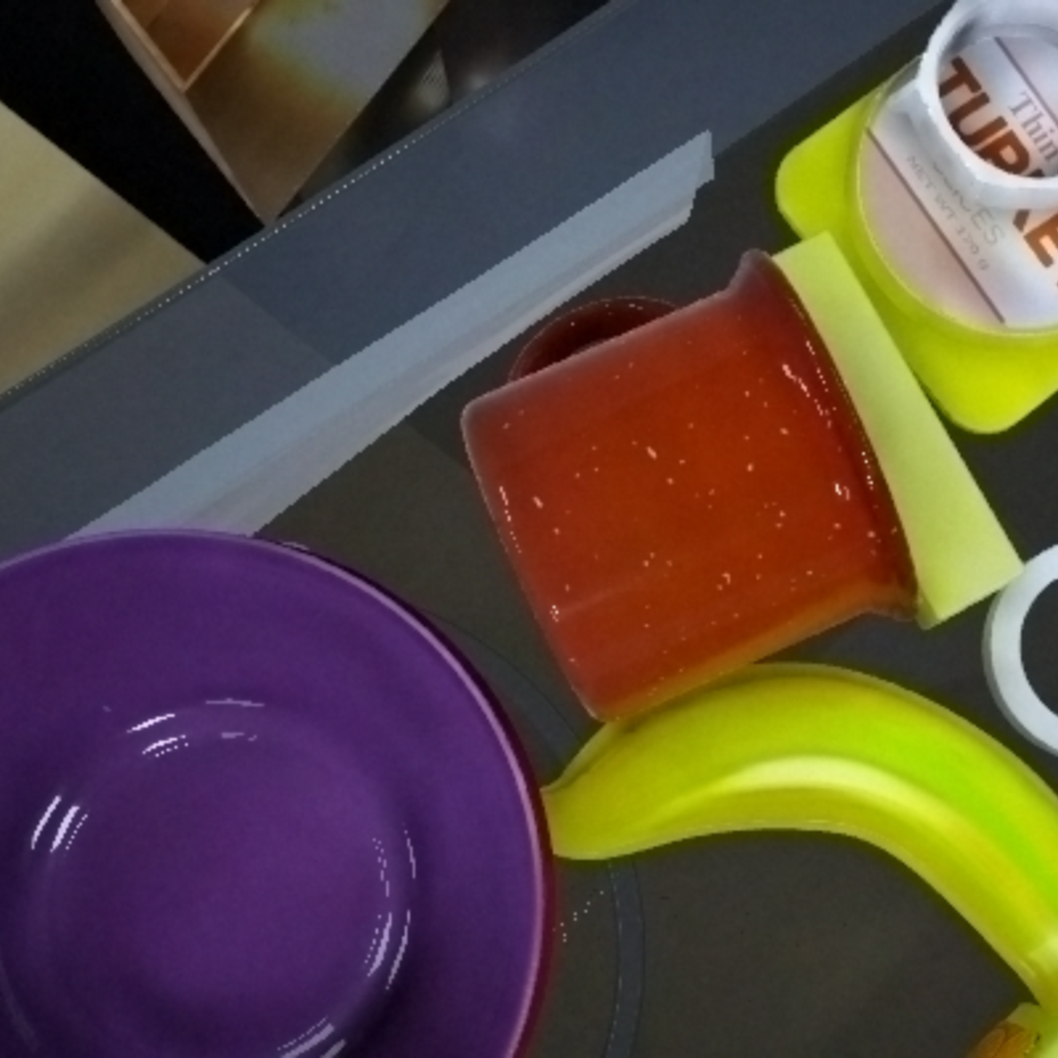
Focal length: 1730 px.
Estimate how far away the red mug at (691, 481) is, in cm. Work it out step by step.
Actual span ≈ 7.8 cm
Edges: (505, 546), (862, 423)
Span in pixels = √((862 − 505)² + (546 − 423)²) = 378 px
Distance = focal length × actual span ÷ span in pixels = 1730 × 7.8 ÷ 378 = 35.7 cm
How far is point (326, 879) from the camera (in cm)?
41.1
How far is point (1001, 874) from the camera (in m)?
0.404
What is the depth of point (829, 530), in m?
0.365
